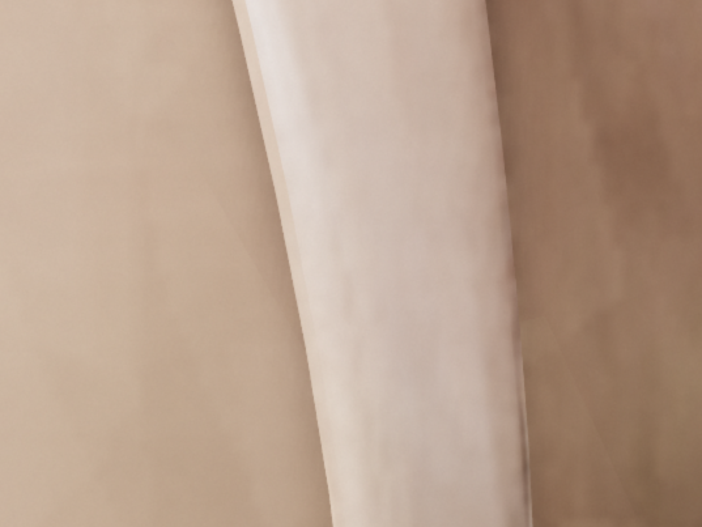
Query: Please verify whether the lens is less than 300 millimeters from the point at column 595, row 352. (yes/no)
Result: yes
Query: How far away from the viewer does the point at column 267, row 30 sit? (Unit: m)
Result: Looking through the camera, the point at column 267, row 30 is about 0.077 meters away.
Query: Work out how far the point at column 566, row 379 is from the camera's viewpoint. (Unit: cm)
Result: The distance from the camera to the point at column 566, row 379 is 11.7 centimeters.
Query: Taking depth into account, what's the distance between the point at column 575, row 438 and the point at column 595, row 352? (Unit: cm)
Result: The distance separating the point at column 575, row 438 and the point at column 595, row 352 is roughly 0.8 centimeters.
